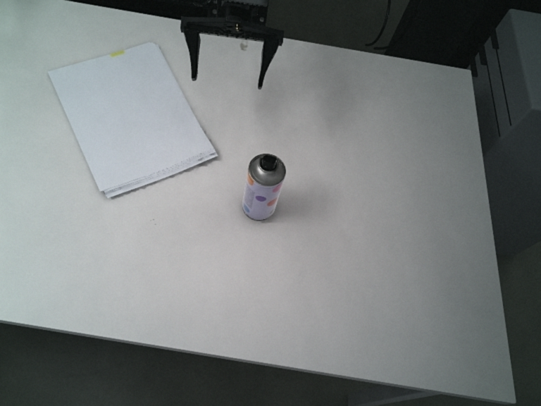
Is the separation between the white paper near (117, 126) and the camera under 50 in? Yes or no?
yes
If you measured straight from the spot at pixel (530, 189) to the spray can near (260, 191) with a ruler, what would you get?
37.0 in
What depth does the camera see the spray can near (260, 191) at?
28.5 in
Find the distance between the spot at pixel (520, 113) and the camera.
40.9 in
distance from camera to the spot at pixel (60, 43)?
37.3 in
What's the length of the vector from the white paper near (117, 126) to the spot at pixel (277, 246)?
14.8 in
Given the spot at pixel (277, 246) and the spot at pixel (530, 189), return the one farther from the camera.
the spot at pixel (530, 189)
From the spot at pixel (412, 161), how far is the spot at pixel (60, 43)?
29.8 in
